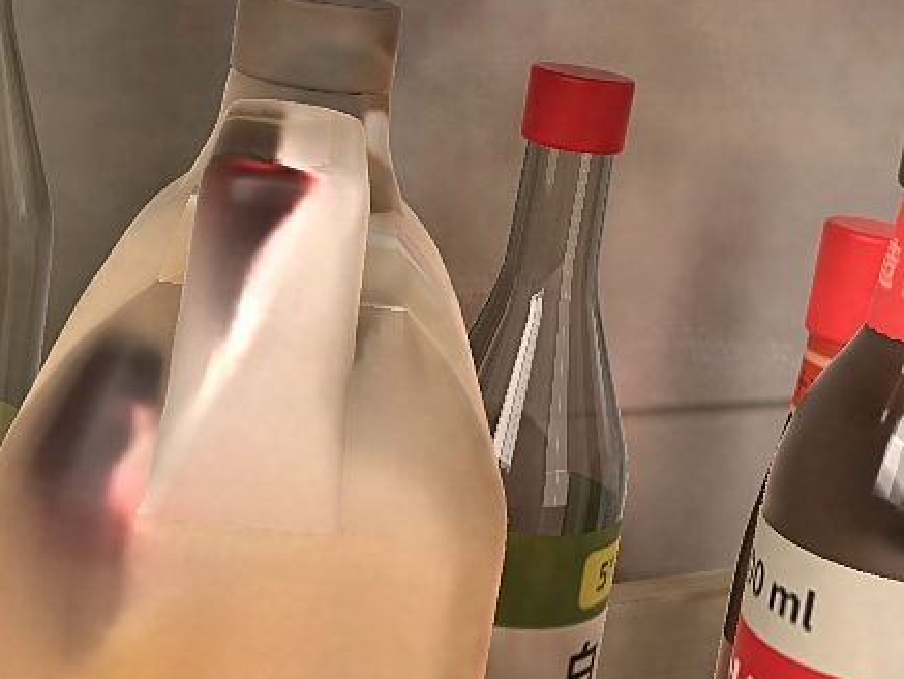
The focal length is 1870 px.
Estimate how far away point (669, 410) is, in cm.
63.1
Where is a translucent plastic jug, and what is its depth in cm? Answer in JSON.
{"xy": [164, 559], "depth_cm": 33.0}
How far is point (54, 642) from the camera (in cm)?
33.1
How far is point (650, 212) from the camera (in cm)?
60.3
